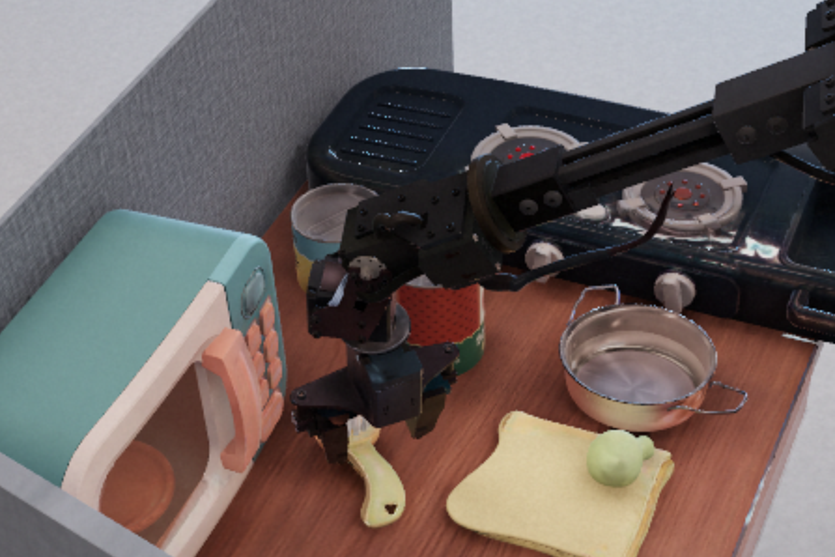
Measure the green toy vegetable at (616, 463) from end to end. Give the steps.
True size ~ 3.4 cm
Opposite edges: (611, 487), (625, 432)
Size in the image = sqrt((625 - 611)**2 + (487 - 432)**2) = 57 px
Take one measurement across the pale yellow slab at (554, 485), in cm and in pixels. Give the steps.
True size ~ 10.6 cm
Opposite edges: (483, 462), (651, 518)
Size in the image = sqrt((651 - 483)**2 + (518 - 462)**2) = 177 px
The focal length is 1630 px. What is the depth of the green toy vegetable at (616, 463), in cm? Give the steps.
Depth = focal length * true size / size in the image = 1630 * 3.4 / 57 = 97.2 cm
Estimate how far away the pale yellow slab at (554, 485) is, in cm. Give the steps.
Depth = focal length * true size / size in the image = 1630 * 10.6 / 177 = 97.6 cm
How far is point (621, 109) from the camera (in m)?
1.20
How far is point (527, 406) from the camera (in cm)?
104.9
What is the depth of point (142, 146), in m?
1.03
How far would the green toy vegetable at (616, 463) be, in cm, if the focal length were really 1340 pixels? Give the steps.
Depth = focal length * true size / size in the image = 1340 * 3.4 / 57 = 79.9 cm
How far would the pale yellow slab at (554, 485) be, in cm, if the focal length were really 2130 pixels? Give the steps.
Depth = focal length * true size / size in the image = 2130 * 10.6 / 177 = 127.6 cm
